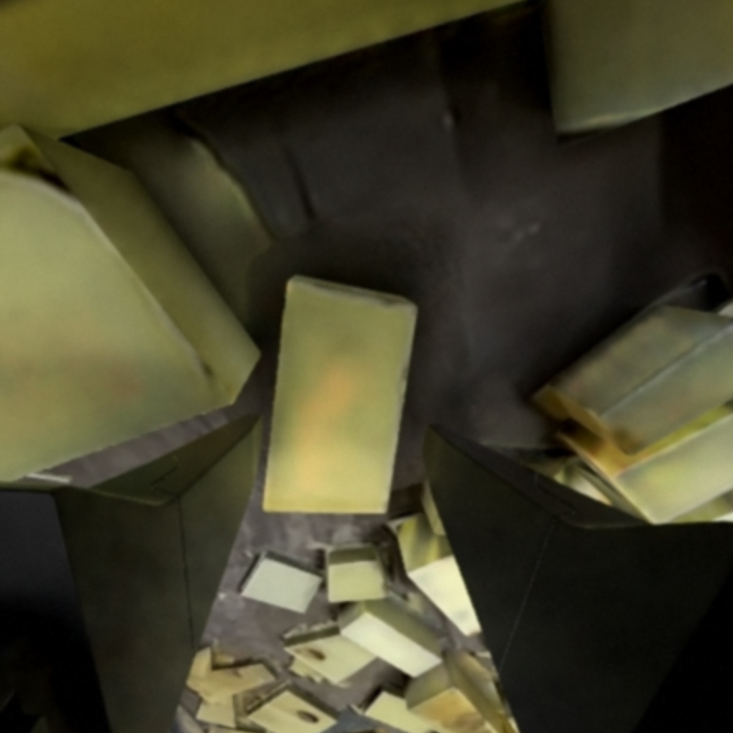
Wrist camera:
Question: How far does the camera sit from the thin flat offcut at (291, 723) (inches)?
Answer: 6.2

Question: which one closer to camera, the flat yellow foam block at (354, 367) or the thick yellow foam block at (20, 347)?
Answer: thick yellow foam block

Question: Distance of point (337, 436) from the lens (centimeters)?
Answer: 10.0

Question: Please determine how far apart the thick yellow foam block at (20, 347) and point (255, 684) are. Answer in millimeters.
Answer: 170

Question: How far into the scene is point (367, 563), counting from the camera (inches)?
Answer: 5.0

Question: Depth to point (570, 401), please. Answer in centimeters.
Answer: 11.2

